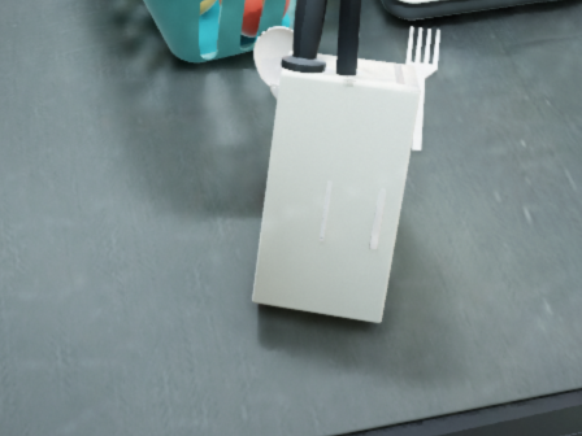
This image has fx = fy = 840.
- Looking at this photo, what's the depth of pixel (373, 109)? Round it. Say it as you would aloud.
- forty-three centimetres
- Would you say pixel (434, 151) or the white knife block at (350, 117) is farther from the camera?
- pixel (434, 151)
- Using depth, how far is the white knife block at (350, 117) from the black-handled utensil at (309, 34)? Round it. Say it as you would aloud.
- five centimetres
